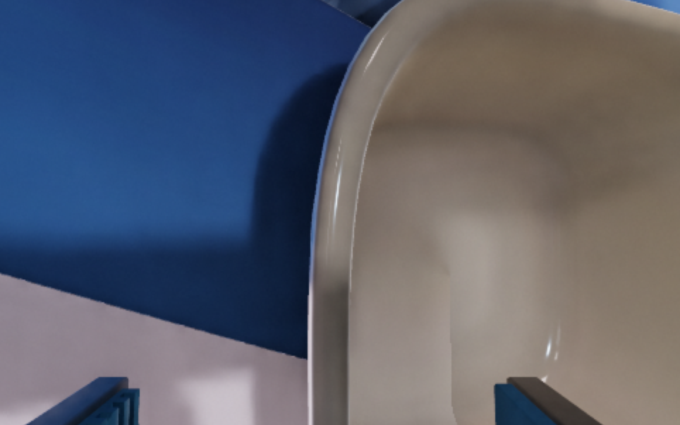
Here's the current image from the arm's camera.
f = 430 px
1. Range to the spot at (157, 45)? Measure in cm.
I'd say 14.3 cm.
2. Depth reading at the spot at (402, 239)? Measure in cm.
About 19.4 cm from the camera.
3. Which has the lower depth value, the spot at (653, 127) or the spot at (367, 50)?
The spot at (367, 50), it seems.
4. Let me know whether the spot at (260, 274) is farther from the camera than 7.5 cm.
Yes.
5. Can you tell how far the spot at (363, 123) is from the camera? Measure in cm.
It's about 8.4 cm away.
